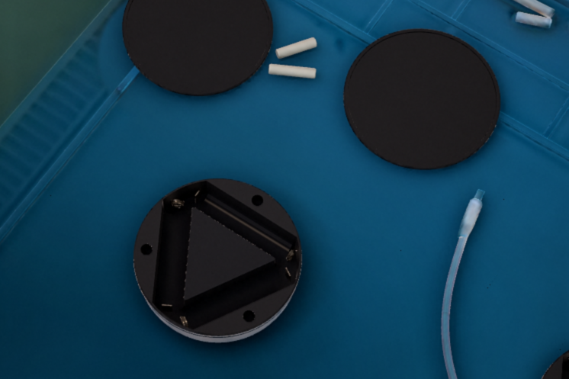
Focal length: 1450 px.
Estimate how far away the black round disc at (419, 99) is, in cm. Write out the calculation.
Real span: about 6.7 cm
Endpoints: (343, 99), (500, 99)
Span in the image = 500 - 343 = 157 px
Depth = focal length * real span / span in the image = 1450 * 6.7 / 157 = 61.9 cm
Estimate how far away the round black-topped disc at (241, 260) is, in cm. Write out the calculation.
Real span: about 6.7 cm
Endpoints: (133, 260), (301, 260)
Span in the image = 301 - 133 = 168 px
Depth = focal length * real span / span in the image = 1450 * 6.7 / 168 = 57.8 cm
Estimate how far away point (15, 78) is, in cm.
63.8
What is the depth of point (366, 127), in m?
0.615
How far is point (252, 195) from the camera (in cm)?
57.9
